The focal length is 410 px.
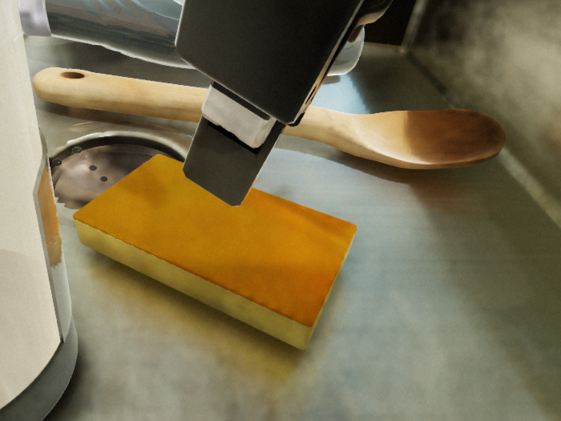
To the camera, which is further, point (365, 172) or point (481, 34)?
point (481, 34)

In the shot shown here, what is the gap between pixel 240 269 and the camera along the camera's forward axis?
0.541ft

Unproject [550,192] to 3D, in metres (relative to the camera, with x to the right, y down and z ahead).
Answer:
(0.174, -0.010, 0.279)

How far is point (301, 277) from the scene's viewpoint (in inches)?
6.51

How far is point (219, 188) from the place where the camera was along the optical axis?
0.413 feet

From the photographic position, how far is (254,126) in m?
0.098

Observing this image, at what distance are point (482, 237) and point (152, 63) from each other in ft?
0.990

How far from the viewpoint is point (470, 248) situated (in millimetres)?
235

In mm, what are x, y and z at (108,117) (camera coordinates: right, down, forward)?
(-124, -66, 294)

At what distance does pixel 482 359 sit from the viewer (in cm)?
17.7

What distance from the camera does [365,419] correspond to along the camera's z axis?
0.146 metres

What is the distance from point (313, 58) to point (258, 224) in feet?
0.403

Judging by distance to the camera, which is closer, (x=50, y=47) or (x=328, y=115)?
(x=328, y=115)

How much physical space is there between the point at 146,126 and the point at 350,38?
180 millimetres

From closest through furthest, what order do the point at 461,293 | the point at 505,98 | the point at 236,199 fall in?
the point at 236,199, the point at 461,293, the point at 505,98

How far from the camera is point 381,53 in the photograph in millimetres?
481

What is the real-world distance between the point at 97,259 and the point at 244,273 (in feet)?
0.252
